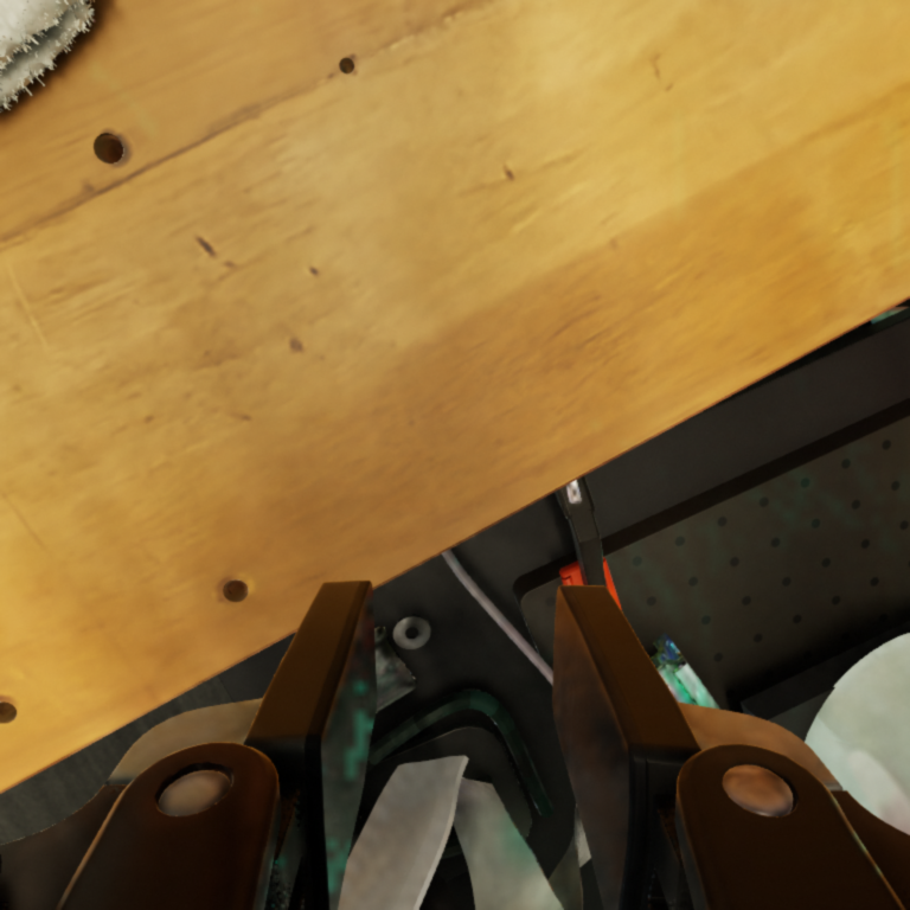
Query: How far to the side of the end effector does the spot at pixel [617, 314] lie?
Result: Right 5.2 cm.
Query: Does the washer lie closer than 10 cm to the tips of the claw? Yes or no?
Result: No.
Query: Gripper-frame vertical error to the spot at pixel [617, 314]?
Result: Up 5.0 cm.
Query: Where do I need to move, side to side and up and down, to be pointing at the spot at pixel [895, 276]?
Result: Right 15.3 cm; up 6.3 cm.
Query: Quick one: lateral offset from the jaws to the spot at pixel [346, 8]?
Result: Left 3.2 cm.
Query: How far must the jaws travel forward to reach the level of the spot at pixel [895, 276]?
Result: Approximately 13.8 cm.
